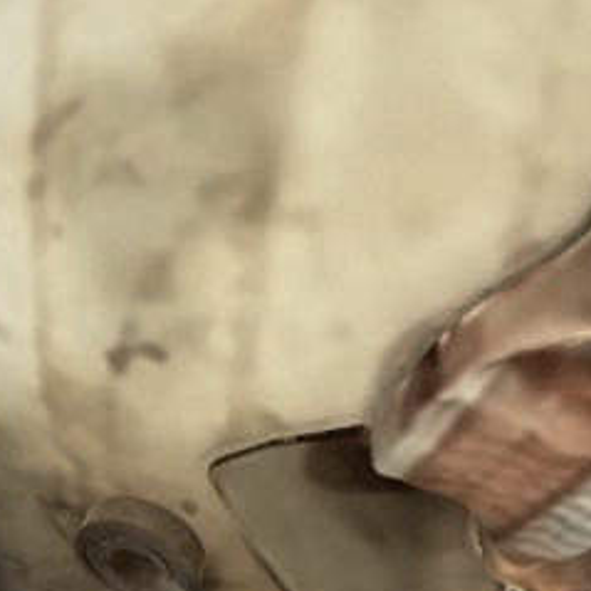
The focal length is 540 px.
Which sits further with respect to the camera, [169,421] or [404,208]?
[169,421]

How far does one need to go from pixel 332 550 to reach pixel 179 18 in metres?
0.124

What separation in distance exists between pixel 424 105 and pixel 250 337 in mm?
57

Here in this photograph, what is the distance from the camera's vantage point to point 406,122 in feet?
0.303

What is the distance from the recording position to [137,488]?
5.04 inches

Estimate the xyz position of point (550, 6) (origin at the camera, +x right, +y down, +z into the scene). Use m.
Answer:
(0.046, -0.054, 0.081)

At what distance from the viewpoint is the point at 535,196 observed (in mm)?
94

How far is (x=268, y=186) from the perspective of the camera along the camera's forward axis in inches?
3.91

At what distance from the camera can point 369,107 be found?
0.303 feet

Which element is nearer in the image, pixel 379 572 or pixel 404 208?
pixel 404 208

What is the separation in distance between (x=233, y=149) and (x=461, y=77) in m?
0.044

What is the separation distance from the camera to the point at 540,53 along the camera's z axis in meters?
0.085

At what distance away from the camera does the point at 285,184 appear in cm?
9.9

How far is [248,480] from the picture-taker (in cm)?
12.0

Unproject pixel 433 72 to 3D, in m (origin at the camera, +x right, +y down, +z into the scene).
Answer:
(0.024, -0.040, 0.089)

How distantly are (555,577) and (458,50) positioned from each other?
11.8 centimetres

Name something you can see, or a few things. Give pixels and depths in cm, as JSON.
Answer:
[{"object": "ball bearing", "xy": [110, 567], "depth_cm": 12.7}]
